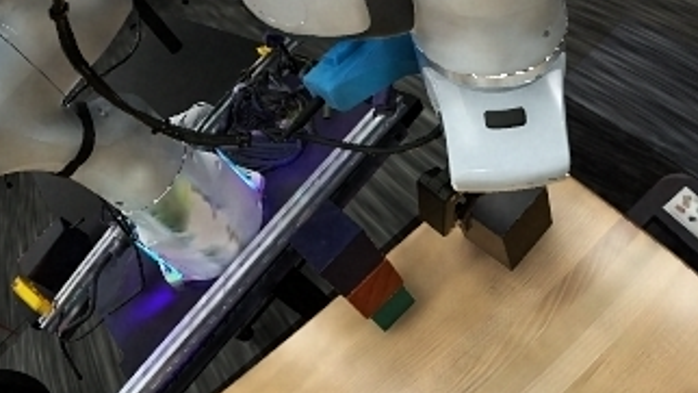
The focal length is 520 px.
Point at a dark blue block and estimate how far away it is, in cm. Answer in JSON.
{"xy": [332, 255], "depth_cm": 39.9}
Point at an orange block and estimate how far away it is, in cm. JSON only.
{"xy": [367, 296], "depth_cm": 44.7}
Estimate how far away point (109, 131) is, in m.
0.464
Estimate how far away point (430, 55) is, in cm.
25.3
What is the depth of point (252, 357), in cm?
176.8
